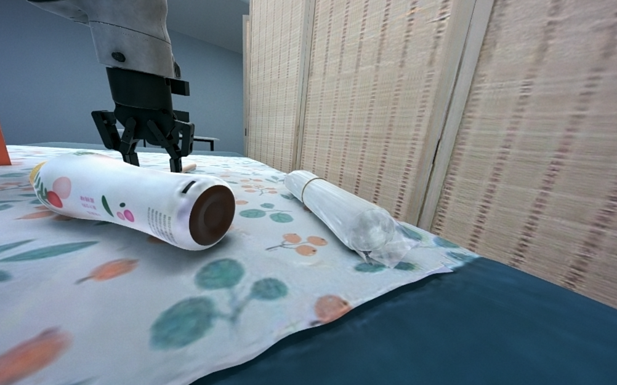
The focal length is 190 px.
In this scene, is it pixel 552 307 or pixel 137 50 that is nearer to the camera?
pixel 552 307

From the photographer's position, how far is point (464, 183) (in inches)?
15.76

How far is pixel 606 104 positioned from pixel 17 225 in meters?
0.718

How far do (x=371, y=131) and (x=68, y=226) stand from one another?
0.577 m

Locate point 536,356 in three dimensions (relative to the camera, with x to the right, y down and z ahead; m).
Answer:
(0.127, 0.091, 0.106)

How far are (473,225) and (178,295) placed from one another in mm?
505

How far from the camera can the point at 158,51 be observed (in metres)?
0.279

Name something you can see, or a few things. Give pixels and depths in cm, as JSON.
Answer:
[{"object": "white bottle", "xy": [72, 194], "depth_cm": 17.2}]

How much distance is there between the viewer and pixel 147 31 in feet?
0.857

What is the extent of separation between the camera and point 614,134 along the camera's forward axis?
27.3cm

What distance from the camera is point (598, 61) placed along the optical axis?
0.907 feet

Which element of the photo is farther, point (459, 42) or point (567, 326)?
point (459, 42)

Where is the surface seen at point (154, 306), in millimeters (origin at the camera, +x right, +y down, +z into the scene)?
(-88, 66, 112)

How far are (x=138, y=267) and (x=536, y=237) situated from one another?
1.840 ft

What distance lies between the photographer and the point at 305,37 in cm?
69.8

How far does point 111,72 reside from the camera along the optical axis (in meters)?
0.271

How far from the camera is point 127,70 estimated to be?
0.898ft
